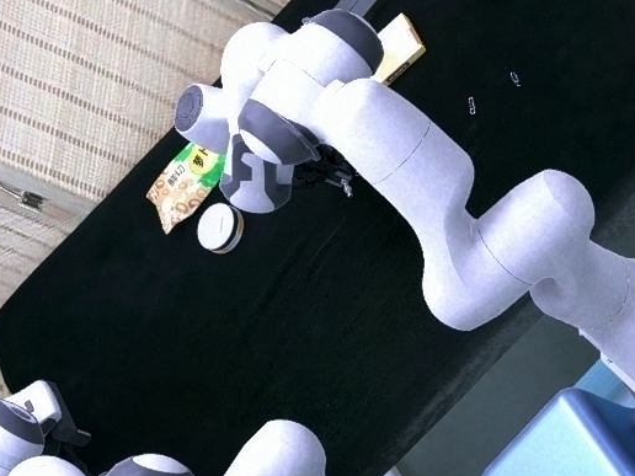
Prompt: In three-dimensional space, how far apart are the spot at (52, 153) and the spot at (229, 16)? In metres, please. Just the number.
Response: 0.52

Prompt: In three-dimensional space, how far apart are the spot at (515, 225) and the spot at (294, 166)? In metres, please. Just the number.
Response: 0.65

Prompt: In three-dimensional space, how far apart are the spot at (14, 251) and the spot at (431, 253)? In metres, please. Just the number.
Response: 1.41

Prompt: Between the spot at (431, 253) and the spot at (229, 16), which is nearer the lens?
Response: spot at (431, 253)

